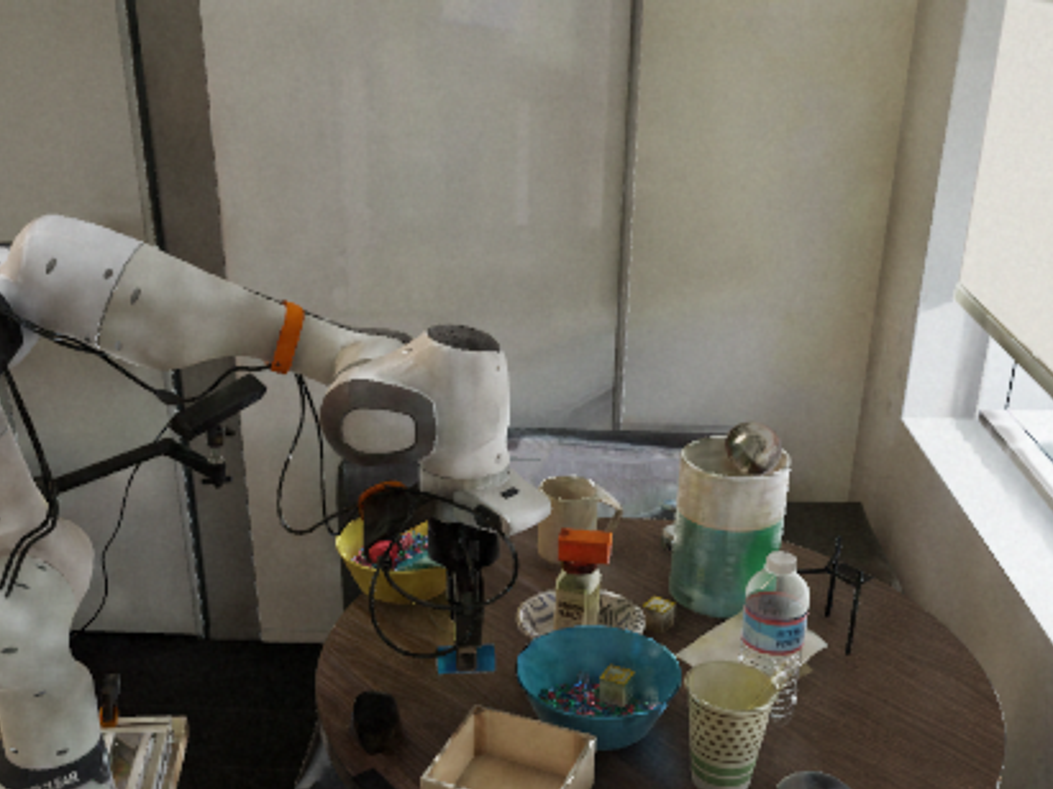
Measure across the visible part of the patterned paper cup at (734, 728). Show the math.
True size ~ 7.2 cm
Edge pixels: (689, 728), (766, 728)
Size in pixels = 766 - 689 = 77 px
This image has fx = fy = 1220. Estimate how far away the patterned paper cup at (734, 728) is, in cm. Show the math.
Distance = focal length * true size / size in pixels = 1220 * 7.2 / 77 = 114.1 cm
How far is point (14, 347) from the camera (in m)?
1.124
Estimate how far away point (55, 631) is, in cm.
128.6
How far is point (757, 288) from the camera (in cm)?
281.7
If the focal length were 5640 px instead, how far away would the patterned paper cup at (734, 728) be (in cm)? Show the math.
Distance = focal length * true size / size in pixels = 5640 * 7.2 / 77 = 527.4 cm
